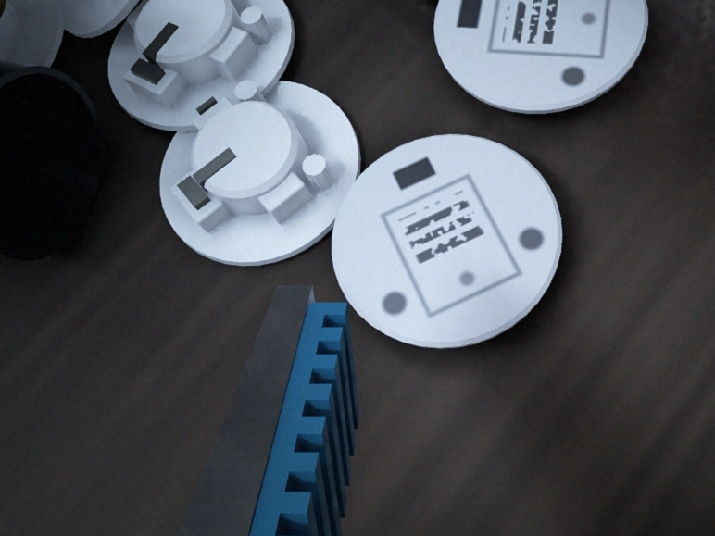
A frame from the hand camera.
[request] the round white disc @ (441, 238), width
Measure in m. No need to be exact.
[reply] Approx. 0.04 meters.
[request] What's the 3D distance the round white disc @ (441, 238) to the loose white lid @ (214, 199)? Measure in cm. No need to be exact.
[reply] Approx. 4 centimeters.
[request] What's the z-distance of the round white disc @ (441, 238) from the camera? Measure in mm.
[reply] Approx. 132 millimeters.
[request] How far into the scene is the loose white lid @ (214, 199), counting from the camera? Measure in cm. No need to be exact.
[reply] Approx. 14 centimeters.
